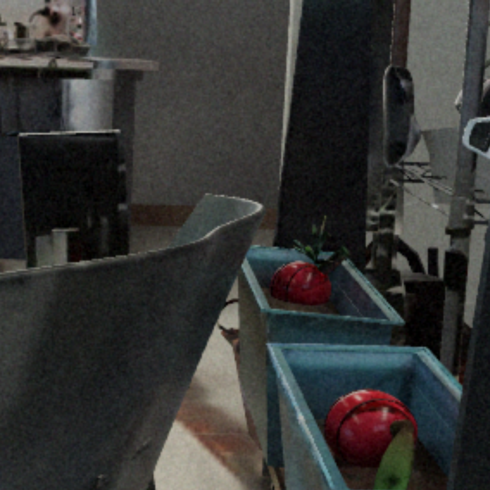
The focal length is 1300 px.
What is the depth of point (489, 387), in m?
0.51
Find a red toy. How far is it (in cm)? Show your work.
Pixel: (389, 427)
Opposite edges: (353, 465), (406, 407)
Span in pixels = √((406 - 353)² + (465 - 407)²) = 79 px
Real span ≈ 4.4 cm
Distance = focal length × real span / span in pixels = 1300 × 4.4 / 79 = 72.4 cm
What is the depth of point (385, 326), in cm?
91.0
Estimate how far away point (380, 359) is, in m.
0.81
